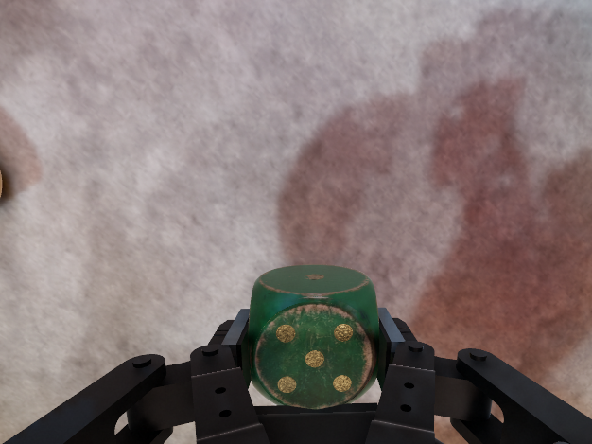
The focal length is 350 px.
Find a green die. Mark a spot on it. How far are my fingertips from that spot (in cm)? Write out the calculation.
Where the fingertips would meet: pixel (313, 332), depth ≈ 15.5 cm
Green die: pixel (298, 306), depth ≈ 12.6 cm
Forward = object depth - fingertip depth = 12.6 - 15.5 = -2.9 cm
Right of the fingertips ≈ -0.4 cm
Down from the fingertips ≈ -1.4 cm
Straight-line distance = sqrt(forward^2 + right^2 + down^2) = sqrt((-2.9)^2 + (-0.4)^2 + (-1.4)^2) = 3.2 cm
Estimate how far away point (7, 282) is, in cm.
21.3
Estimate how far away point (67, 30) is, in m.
0.182
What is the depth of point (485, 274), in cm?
23.2
